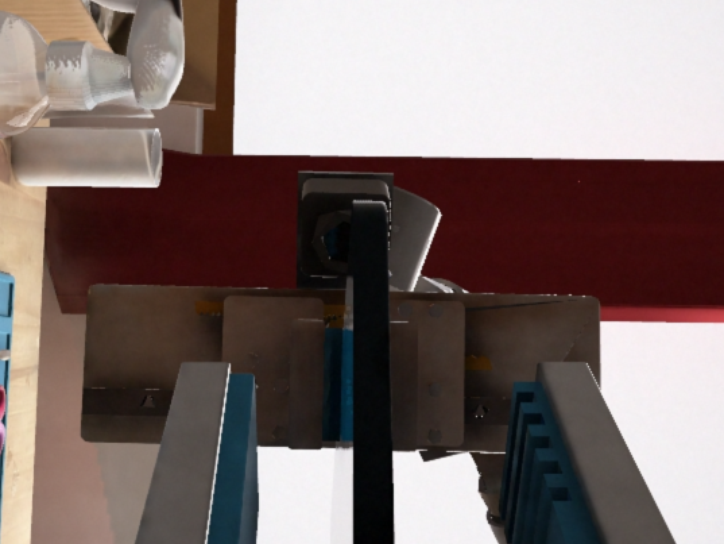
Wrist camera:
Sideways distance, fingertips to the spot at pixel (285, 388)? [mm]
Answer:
left: 16 mm
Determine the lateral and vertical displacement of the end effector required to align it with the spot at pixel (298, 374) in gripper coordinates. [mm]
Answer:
left: 11 mm / down: 21 mm
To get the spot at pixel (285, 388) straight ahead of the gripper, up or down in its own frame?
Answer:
down
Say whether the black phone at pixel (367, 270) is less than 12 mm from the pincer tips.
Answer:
nope
